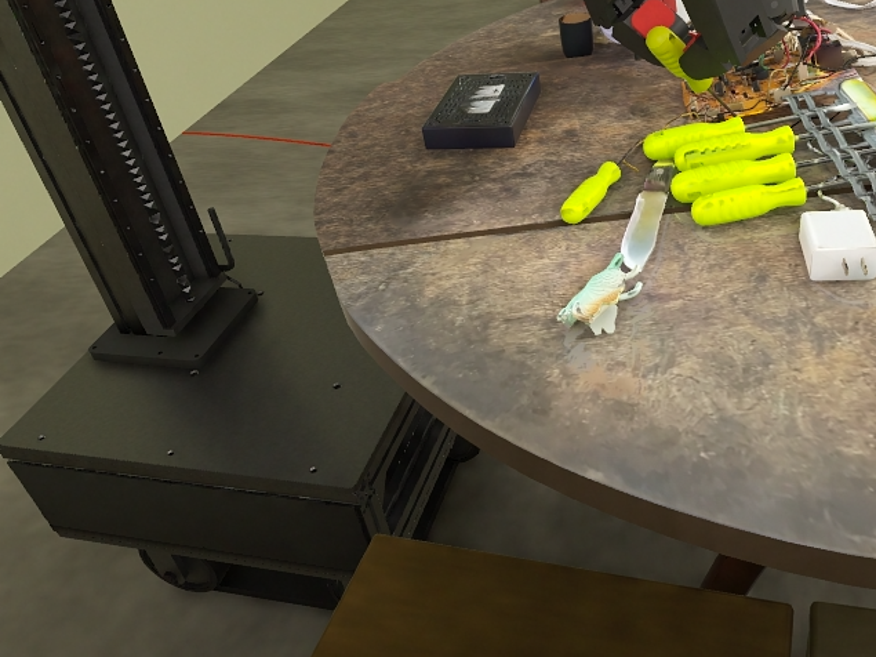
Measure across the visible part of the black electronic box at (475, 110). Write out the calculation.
Physical size ≈ 10.2 cm
Edge pixels: (434, 110), (532, 110)
Apparent size = 532 − 434 = 98 px
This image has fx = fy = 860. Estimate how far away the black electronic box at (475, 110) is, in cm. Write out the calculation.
Depth = focal length × physical size ÷ apparent size = 860 × 10.2 ÷ 98 = 89.5 cm
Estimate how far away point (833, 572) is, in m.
0.460
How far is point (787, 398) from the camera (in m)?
0.539
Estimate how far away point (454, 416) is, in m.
0.578
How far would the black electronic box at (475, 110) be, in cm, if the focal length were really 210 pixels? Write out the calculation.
Depth = focal length × physical size ÷ apparent size = 210 × 10.2 ÷ 98 = 21.9 cm
